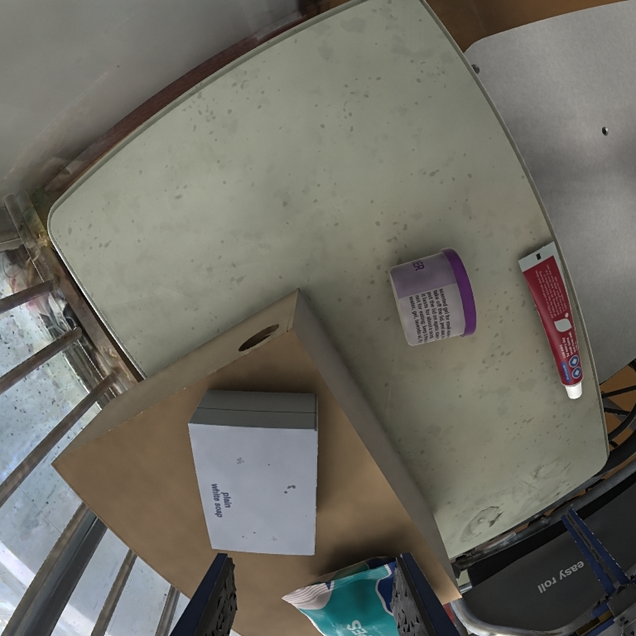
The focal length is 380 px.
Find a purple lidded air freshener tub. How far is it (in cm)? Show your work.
Pixel: (420, 312)
Opposite edges: (418, 259), (438, 339)
Span in pixels = sqrt((438 - 418)^2 + (339 - 259)^2) = 82 px
True span: about 5.4 cm
Distance = focal length * true span / span in pixels = 380 * 5.4 / 82 = 25.0 cm
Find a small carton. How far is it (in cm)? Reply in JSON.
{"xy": [272, 469], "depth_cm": 16.5}
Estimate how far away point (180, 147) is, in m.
0.253
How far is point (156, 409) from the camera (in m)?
0.195
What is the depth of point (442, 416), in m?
0.315
